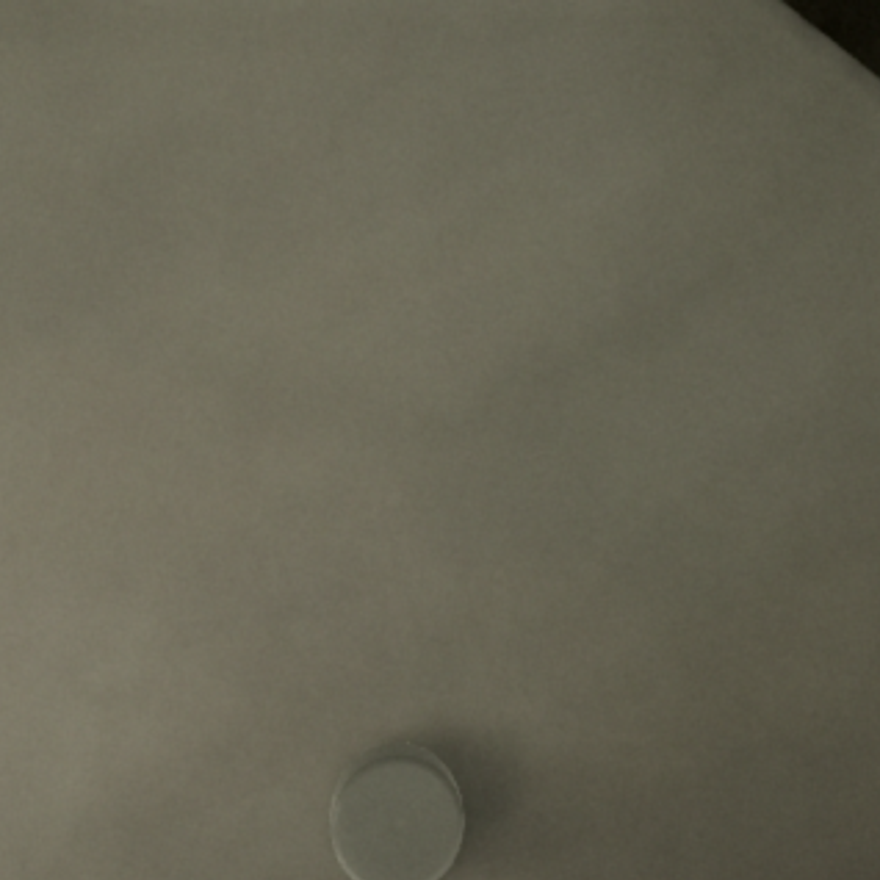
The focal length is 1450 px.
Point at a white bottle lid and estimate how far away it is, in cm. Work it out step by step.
Pixel: (377, 834)
Opposite edges: (329, 819), (464, 819)
Span in the image = 464 - 329 = 135 px
Physical span ≈ 2.6 cm
Distance = focal length × physical span / span in the image = 1450 × 2.6 / 135 = 27.9 cm
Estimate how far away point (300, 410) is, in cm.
27.6
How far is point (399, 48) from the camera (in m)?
0.266
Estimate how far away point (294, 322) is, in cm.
27.4
